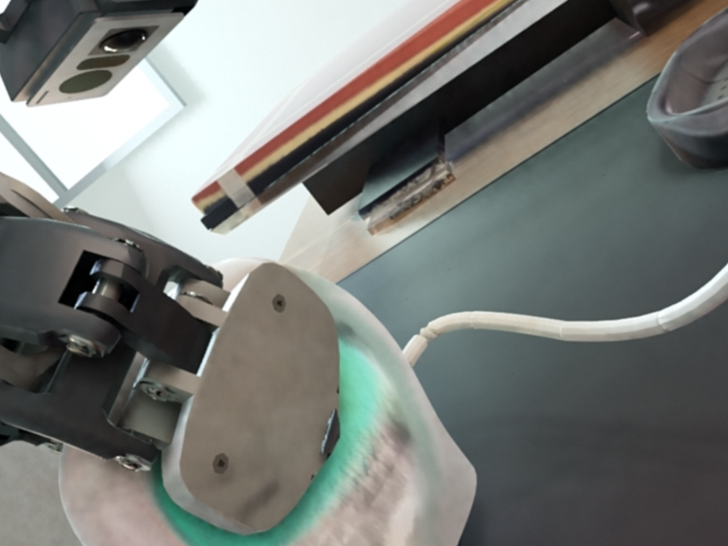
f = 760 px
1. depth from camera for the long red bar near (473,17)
51 cm
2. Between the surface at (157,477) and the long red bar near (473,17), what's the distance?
42 cm
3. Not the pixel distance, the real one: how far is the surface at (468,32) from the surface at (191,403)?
42 cm
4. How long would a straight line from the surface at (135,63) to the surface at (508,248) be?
24 cm
